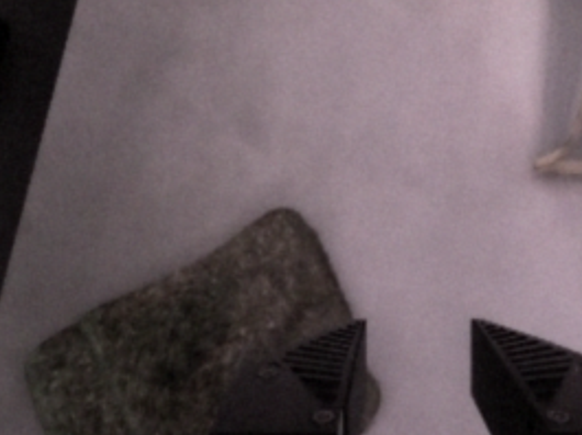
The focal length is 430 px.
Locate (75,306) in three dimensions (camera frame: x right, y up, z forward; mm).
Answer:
(-105, -45, 259)

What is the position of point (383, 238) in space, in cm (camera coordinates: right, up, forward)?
(5.7, -1.2, 25.1)

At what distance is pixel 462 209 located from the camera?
0.249 meters

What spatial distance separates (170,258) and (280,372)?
15.8cm

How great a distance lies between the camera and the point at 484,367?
12.4cm

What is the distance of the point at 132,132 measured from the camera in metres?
0.271

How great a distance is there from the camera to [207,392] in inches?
9.40

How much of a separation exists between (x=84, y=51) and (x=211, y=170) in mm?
102

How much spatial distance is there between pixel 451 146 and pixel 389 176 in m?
0.046

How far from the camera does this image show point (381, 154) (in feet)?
0.849

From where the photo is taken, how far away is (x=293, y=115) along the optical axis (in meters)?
0.266

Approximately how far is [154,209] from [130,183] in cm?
2.0

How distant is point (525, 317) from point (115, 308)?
0.228 meters

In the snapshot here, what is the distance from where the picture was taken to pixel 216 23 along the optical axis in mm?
279

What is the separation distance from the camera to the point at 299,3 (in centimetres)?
27.8

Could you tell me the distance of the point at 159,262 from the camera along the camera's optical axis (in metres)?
0.259

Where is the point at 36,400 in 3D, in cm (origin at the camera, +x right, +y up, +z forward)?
(-11.7, -8.9, 25.0)
